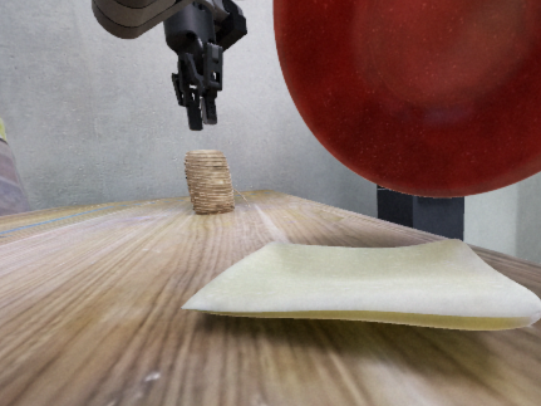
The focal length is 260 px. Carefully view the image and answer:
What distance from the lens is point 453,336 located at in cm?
7.3

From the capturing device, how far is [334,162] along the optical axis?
108.8cm

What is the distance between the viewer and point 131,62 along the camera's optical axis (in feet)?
3.173

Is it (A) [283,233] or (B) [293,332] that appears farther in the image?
(A) [283,233]

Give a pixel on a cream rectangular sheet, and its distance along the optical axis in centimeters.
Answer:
(475, 294), 5.2 centimeters

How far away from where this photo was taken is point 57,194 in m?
0.970

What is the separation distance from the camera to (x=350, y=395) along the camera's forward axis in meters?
0.059

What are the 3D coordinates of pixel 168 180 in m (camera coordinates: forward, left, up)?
(1.011, 0.363, 0.080)

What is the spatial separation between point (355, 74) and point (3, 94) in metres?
1.192

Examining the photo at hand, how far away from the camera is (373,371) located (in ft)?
0.212

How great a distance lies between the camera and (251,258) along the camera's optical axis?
129 millimetres

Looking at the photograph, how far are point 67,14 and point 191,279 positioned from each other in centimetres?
118.7

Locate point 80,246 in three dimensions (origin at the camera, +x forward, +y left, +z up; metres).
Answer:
(0.261, 0.173, -0.042)

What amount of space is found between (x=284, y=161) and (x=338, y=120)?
87.3 centimetres

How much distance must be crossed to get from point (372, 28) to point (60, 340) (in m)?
0.230

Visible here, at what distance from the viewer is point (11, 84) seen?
931 mm

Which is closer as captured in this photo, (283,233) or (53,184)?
(283,233)
